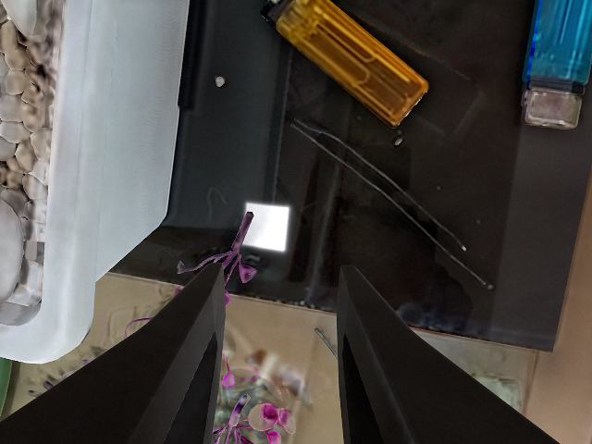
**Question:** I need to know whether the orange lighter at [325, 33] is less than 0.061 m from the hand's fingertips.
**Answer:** no

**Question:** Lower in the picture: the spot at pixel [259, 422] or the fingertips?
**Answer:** the spot at pixel [259, 422]

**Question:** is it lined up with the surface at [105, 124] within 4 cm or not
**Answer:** no

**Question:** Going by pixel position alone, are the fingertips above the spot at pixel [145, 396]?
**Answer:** yes

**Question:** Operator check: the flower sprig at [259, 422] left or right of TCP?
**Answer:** left

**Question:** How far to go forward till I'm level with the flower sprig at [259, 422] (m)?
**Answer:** 0.053 m

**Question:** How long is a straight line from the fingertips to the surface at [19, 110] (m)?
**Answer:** 0.088 m

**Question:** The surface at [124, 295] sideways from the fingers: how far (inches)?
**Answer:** 3.3 in to the left

